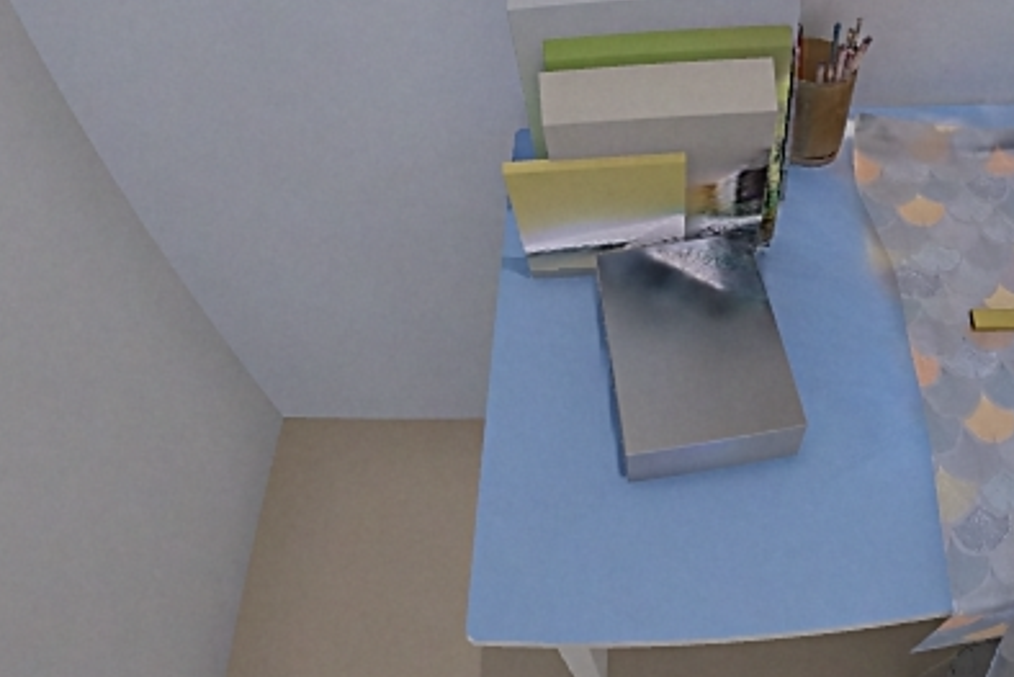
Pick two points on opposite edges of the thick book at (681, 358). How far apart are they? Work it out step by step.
True size ≈ 15.0 cm
Endpoints: (610, 369), (781, 343)
Size in pixels = √((781 - 610)² + (369 - 343)²) = 173 px
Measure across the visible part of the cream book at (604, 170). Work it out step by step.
True size ≈ 23.1 cm
Endpoints: (504, 178), (771, 159)
Size in pixels = √((771 - 504)² + (178 - 159)²) = 268 px
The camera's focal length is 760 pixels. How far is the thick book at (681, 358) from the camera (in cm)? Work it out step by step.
Depth = focal length × true size / size in pixels = 760 × 15.0 / 173 = 65.9 cm
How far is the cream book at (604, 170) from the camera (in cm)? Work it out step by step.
Depth = focal length × true size / size in pixels = 760 × 23.1 / 268 = 65.5 cm
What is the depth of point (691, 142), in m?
0.61
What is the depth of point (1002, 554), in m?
0.50
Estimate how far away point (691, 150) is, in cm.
62.0
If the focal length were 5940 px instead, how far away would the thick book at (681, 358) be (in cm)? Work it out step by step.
Depth = focal length × true size / size in pixels = 5940 × 15.0 / 173 = 515.0 cm
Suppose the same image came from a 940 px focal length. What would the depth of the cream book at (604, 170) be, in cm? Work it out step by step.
Depth = focal length × true size / size in pixels = 940 × 23.1 / 268 = 81.0 cm
